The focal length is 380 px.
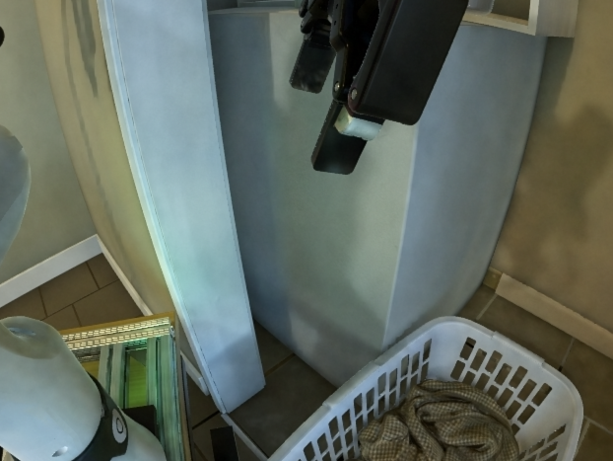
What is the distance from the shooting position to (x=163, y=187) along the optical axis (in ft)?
1.62

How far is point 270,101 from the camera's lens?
2.048 ft

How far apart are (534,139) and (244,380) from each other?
95.0cm

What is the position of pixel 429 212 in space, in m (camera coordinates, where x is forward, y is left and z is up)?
(0.564, -0.189, 0.028)

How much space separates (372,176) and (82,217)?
1181 millimetres

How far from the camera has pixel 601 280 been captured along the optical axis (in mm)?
835

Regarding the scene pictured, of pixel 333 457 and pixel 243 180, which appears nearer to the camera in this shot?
pixel 333 457

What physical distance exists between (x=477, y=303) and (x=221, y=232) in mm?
881

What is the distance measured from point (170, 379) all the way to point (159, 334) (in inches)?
3.48

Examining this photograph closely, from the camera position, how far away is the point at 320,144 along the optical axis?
0.567 feet

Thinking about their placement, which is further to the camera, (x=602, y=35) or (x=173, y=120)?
(x=602, y=35)

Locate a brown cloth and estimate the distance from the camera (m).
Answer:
[417, 442], 0.661 m

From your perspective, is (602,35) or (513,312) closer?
(602,35)

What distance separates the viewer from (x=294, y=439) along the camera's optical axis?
54.3 centimetres

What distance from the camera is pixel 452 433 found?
67.4 centimetres

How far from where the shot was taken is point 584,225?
828mm

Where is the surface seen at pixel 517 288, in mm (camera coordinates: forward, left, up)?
(1065, -672, -182)

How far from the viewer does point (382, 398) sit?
0.86m
